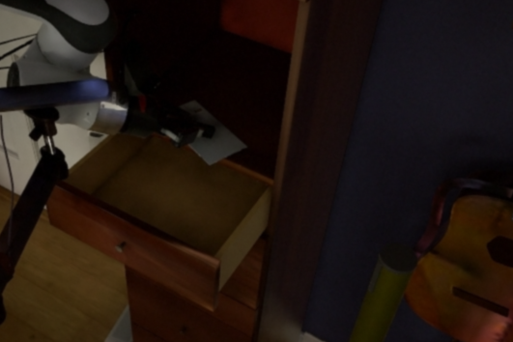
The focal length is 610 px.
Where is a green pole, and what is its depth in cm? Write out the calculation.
Position in the image: (396, 270)
Edges: (362, 304), (394, 315)
Apparent span = √((394 − 362)² + (315 − 304)²) = 34 px
True span ≈ 6.3 cm
Distance = focal length × true span ÷ apparent span = 610 × 6.3 ÷ 34 = 113.0 cm
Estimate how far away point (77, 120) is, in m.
0.960
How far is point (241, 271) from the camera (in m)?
1.223
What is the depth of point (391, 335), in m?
1.780
